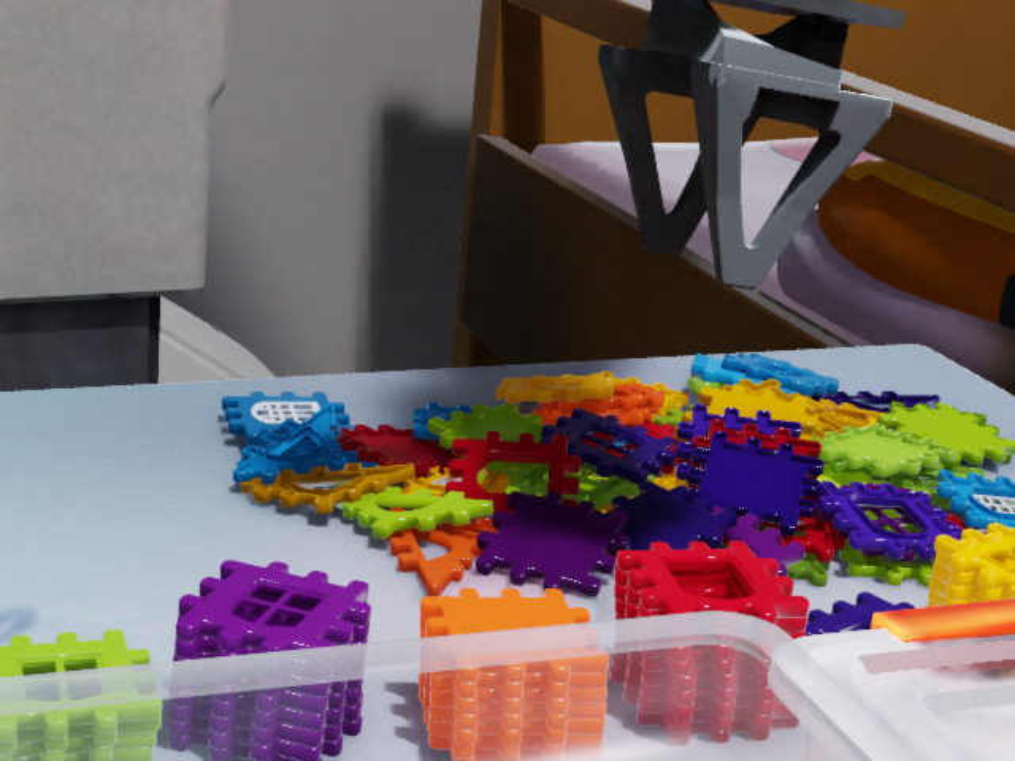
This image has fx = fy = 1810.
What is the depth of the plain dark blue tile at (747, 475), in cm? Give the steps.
True size ≈ 5.1 cm
Opposite edges: (691, 455), (805, 496)
Apparent size = √((805 − 691)² + (496 − 455)²) = 121 px
Distance from the camera = focal length × true size ÷ apparent size = 1810 × 5.1 ÷ 121 = 76.3 cm
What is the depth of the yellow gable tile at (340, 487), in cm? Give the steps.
True size ≈ 6.0 cm
Opposite edges: (252, 496), (399, 482)
Apparent size = √((399 − 252)² + (496 − 482)²) = 148 px
Distance from the camera = focal length × true size ÷ apparent size = 1810 × 6.0 ÷ 148 = 73.4 cm
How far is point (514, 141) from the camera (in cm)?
177.1
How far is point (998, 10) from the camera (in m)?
1.942
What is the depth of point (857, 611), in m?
0.669
